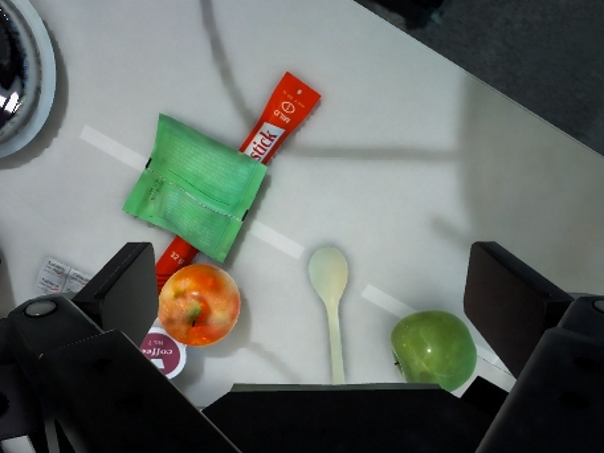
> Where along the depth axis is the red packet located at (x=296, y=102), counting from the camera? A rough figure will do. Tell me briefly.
I'd estimate 37 centimeters.
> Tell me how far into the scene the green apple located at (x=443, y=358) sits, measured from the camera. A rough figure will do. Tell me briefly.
That's 36 centimeters.
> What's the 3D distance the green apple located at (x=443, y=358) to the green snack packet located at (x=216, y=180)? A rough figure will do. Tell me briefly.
About 23 centimeters apart.
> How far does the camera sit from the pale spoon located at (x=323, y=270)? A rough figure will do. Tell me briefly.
Somewhere near 41 centimeters.
